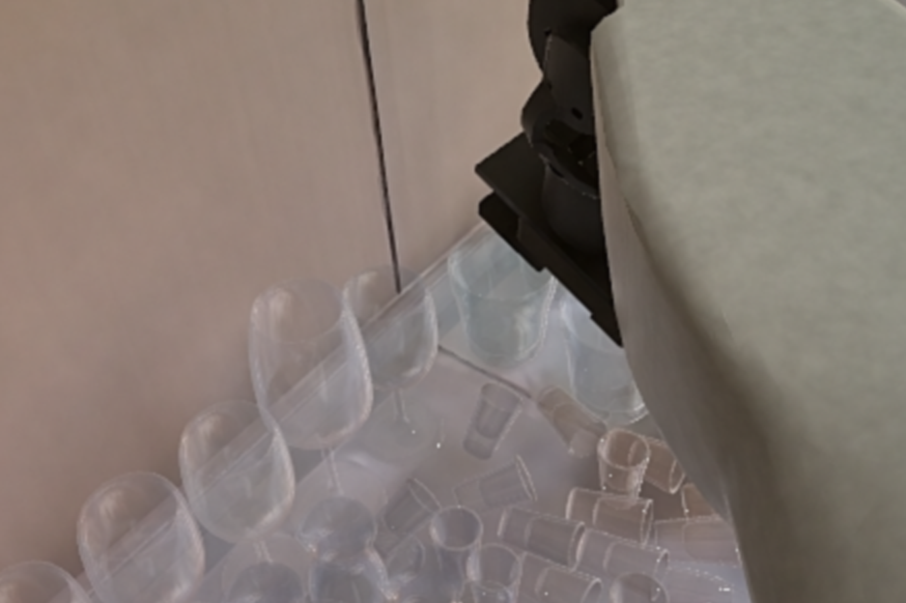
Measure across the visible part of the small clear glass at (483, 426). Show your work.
True size ≈ 5.8 cm
Endpoints: (467, 453), (508, 387)
Size in pixels = √((508 − 467)² + (453 − 387)²) = 78 px
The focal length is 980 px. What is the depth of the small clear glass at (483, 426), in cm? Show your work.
Depth = focal length × true size / size in pixels = 980 × 5.8 / 78 = 72.9 cm
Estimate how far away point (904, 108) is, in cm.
22.3
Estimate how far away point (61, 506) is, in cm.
62.0
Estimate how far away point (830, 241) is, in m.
0.21
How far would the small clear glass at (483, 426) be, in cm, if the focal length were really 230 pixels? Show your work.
Depth = focal length × true size / size in pixels = 230 × 5.8 / 78 = 17.1 cm
